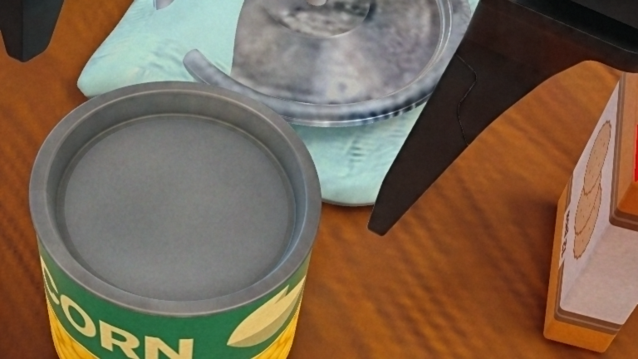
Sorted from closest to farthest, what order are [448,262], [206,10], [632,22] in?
[632,22], [448,262], [206,10]

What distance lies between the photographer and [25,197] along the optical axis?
0.305 m

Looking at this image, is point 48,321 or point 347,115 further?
point 347,115

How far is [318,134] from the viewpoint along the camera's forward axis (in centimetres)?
32.4

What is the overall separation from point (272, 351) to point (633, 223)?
9.0 centimetres

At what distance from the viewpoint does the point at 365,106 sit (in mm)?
318

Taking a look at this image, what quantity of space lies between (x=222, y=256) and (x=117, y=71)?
0.097 metres

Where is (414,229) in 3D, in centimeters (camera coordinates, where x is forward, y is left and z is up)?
(31.4, -2.7, -1.5)

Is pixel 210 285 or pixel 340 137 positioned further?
pixel 340 137

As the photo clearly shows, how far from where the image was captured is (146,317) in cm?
22.7

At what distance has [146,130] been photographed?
0.261 m

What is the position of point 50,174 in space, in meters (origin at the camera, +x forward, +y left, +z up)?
(0.243, 0.060, 0.001)

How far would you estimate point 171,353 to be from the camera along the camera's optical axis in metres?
0.239

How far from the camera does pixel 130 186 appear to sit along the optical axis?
251 mm

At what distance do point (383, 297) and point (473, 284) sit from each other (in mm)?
27

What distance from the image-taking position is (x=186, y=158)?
258 mm

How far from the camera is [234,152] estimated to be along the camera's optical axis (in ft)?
0.857

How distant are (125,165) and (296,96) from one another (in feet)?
0.265

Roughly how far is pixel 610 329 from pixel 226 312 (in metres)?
0.112

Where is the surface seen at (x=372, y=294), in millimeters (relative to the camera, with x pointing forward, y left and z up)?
(299, -15, -32)

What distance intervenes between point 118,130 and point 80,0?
4.27 inches

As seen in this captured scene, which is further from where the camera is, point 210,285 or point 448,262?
point 448,262

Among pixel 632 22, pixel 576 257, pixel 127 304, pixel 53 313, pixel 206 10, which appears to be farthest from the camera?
pixel 206 10
